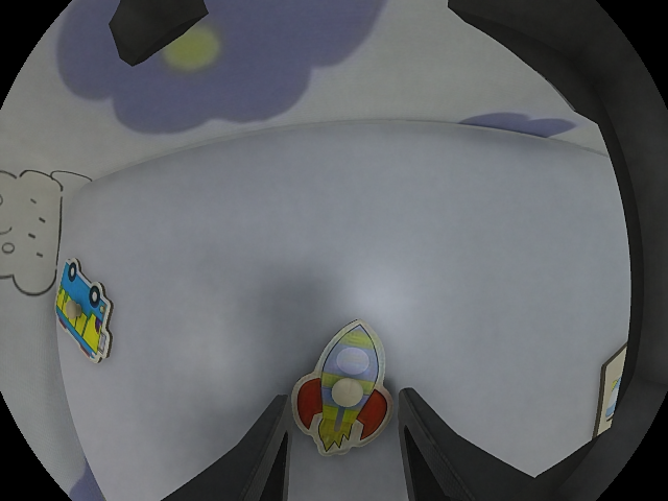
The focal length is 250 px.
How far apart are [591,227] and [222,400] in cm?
27.8

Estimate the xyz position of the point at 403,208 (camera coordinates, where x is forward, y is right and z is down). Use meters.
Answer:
(0.122, 0.035, -0.021)

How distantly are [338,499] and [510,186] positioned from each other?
21.0 cm

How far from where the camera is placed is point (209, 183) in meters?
0.126

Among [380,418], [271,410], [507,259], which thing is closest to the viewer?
[271,410]

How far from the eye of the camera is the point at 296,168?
0.127 meters

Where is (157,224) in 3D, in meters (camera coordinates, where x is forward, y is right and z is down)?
(0.120, -0.103, -0.015)

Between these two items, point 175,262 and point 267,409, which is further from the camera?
point 175,262

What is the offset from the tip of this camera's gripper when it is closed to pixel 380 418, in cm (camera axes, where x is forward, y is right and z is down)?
(0.8, 1.7, 1.6)

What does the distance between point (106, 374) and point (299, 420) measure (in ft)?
0.421

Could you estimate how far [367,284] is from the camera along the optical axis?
4.48 inches

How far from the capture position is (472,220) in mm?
121

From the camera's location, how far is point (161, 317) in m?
0.108

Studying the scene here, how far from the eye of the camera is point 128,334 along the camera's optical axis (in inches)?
4.12

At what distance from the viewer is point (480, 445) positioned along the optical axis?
0.303ft

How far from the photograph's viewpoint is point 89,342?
0.323 ft

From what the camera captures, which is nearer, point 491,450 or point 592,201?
point 491,450

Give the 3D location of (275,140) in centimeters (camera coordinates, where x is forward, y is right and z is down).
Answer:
(13.2, -3.4, -6.4)

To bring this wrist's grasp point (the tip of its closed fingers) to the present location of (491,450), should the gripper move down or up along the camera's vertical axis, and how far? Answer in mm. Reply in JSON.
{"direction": "down", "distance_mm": 55}

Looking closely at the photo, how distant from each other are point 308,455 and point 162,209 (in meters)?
0.156

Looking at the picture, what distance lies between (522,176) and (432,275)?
101 mm

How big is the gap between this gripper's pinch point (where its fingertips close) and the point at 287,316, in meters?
0.046

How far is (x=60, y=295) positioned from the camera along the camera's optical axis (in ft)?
0.342

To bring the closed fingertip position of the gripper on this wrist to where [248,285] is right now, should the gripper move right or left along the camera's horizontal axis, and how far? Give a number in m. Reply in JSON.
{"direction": "left", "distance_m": 0.045}

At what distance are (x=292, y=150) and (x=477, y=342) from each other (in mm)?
142

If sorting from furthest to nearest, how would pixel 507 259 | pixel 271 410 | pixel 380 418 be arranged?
1. pixel 507 259
2. pixel 380 418
3. pixel 271 410

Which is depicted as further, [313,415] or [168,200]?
[168,200]
